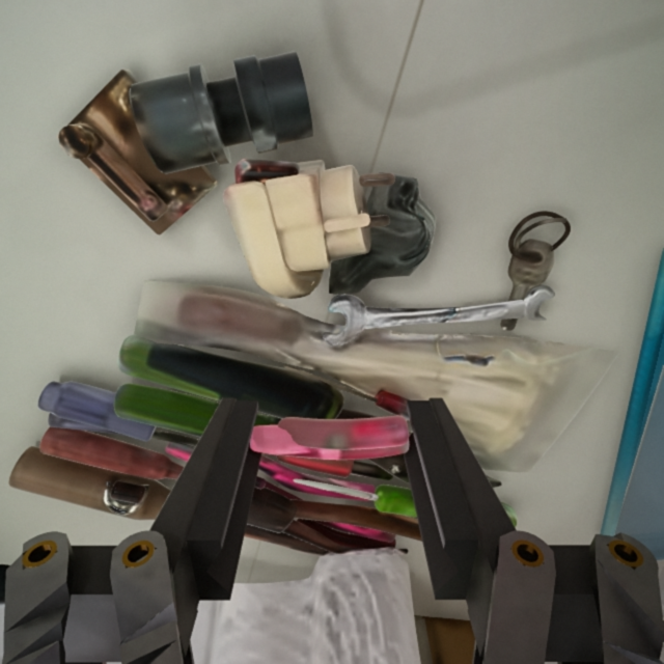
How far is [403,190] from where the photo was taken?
183 millimetres

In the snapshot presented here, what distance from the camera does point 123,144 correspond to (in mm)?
175

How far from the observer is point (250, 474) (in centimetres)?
13.5

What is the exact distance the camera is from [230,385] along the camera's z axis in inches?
8.23

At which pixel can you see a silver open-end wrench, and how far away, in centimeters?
(534,297), 21.5 centimeters

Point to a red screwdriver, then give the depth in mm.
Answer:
(67, 439), 244 mm

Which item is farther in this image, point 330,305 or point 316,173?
point 330,305

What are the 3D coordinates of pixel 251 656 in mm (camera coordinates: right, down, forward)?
(-51, 207, 270)

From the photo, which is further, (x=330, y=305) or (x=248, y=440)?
(x=330, y=305)

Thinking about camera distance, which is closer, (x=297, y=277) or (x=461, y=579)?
(x=461, y=579)

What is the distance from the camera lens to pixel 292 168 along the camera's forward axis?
0.153 metres

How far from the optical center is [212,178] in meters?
0.184

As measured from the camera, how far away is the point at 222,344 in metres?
0.204

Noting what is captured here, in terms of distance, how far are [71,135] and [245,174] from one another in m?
0.071

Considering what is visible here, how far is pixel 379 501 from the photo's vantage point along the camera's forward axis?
27.2cm

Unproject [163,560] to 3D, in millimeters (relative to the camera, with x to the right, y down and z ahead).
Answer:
(-33, 45, 84)

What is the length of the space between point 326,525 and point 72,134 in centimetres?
26.9

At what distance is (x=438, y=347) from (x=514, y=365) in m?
0.043

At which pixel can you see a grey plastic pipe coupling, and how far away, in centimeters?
[270, 101], 14.7 centimeters

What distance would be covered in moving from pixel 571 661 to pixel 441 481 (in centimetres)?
4.4

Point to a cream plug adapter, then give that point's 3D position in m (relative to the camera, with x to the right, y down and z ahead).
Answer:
[316,202], at (-0.006, -0.047, 0.156)

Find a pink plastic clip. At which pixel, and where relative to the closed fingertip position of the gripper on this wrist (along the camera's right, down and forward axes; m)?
(297, 436), offset (-0.011, 0.002, -0.013)
